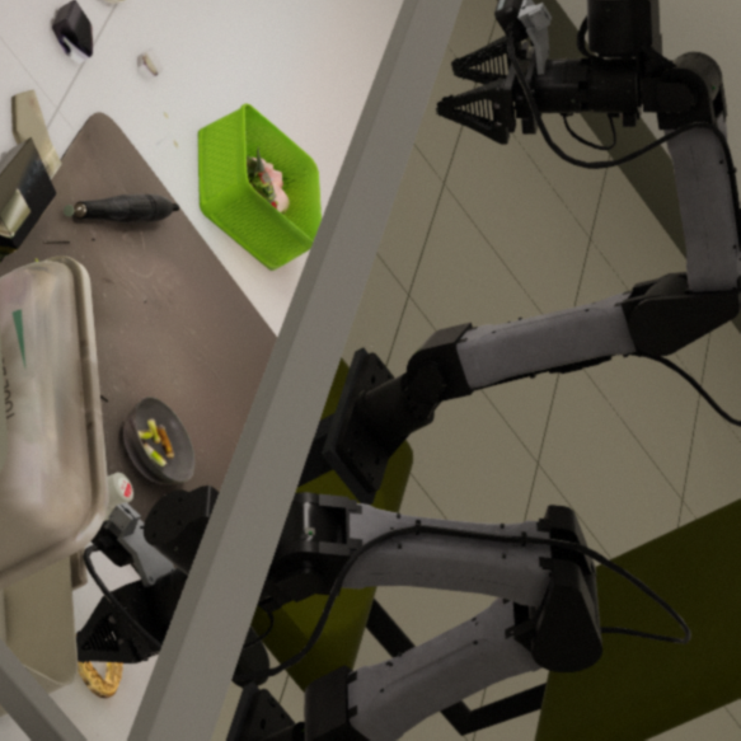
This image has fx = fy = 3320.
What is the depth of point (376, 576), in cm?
289.2
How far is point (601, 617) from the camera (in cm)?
425.5
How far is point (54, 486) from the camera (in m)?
2.654
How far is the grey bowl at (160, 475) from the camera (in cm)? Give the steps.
True size ≈ 9.1 cm
Opposite edges: (137, 403), (177, 482)
Apparent size = √((177 − 137)² + (482 − 403)²) = 89 px
Distance = focal length × true size / apparent size = 3320 × 9.1 / 89 = 339.5 cm
